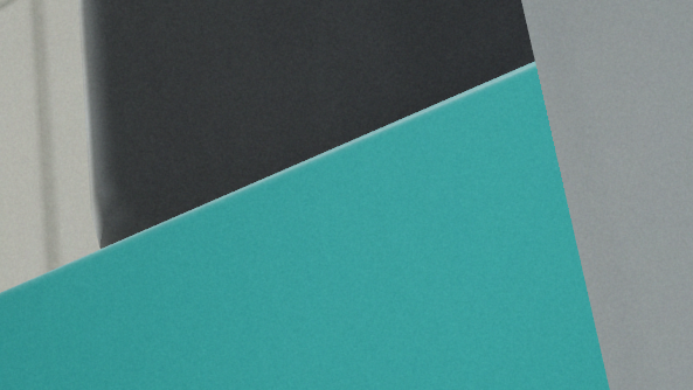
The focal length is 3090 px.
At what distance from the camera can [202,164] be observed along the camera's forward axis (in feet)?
2.925

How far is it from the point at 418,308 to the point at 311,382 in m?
0.027

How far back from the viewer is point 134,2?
976 millimetres

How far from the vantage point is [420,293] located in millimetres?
637

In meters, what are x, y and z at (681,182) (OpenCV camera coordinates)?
(0.026, -0.001, 0.238)

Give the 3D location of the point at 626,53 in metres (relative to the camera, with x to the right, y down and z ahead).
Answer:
(0.023, -0.012, 0.253)

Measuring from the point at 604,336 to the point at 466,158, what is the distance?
42.6 cm

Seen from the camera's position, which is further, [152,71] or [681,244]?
[152,71]

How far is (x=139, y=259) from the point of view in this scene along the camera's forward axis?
70.3 cm

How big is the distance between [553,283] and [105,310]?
0.126 meters

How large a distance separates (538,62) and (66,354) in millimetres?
439

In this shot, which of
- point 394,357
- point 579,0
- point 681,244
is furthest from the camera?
point 394,357

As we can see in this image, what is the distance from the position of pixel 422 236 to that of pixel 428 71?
0.214m

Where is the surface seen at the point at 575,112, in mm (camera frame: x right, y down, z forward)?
(19, -7, 254)

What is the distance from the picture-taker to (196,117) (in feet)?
2.987

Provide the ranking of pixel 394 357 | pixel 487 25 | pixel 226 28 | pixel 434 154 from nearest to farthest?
pixel 394 357 < pixel 434 154 < pixel 487 25 < pixel 226 28

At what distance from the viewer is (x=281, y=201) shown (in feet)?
2.257

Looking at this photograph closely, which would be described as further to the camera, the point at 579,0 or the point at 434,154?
the point at 434,154

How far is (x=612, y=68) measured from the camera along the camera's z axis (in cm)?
25.3

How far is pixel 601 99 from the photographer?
0.251 meters

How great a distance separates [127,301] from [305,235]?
1.87 inches

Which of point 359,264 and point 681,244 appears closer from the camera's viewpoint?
point 681,244

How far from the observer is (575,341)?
23.61 inches
